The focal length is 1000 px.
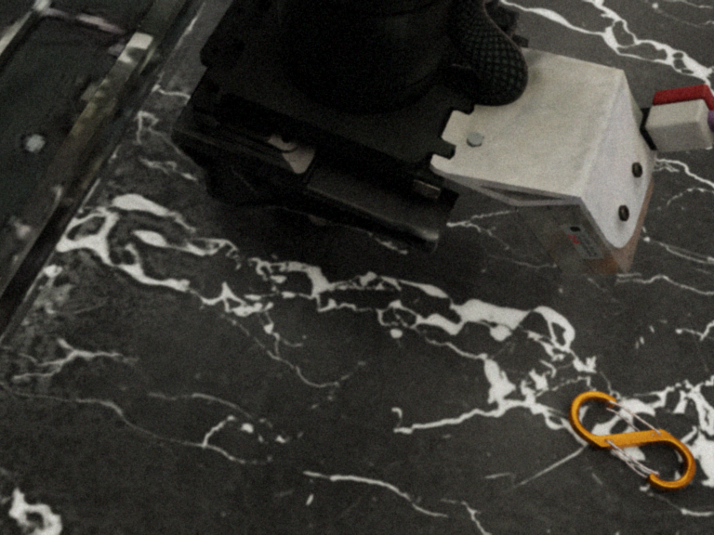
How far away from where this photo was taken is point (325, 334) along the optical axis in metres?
0.404

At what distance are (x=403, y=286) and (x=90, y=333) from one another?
0.423 feet

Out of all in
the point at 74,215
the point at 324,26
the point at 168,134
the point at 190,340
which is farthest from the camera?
the point at 168,134

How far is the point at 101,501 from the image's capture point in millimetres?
354

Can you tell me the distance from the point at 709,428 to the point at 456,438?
0.102 metres

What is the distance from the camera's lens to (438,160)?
1.054 ft

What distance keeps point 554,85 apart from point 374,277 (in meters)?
0.127

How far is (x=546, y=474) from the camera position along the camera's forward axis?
380 millimetres

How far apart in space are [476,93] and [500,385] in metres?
0.127

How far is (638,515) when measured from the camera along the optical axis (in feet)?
1.229

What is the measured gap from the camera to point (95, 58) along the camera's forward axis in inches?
18.99

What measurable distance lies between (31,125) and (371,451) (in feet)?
0.717

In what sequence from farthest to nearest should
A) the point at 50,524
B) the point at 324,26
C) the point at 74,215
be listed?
the point at 74,215, the point at 50,524, the point at 324,26

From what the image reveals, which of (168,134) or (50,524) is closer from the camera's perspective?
(50,524)

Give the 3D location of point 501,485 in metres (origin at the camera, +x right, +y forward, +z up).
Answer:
(0.054, 0.375, -0.081)

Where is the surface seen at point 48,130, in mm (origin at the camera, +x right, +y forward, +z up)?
(-141, 454, 63)

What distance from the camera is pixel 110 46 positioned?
48.8 cm

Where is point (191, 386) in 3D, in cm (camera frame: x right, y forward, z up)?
(-6.4, 38.4, -4.6)

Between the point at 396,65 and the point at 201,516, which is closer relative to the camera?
the point at 396,65

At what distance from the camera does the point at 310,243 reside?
429 mm

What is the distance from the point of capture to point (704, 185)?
0.474m

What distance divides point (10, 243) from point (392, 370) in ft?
0.552

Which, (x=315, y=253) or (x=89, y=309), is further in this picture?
(x=315, y=253)
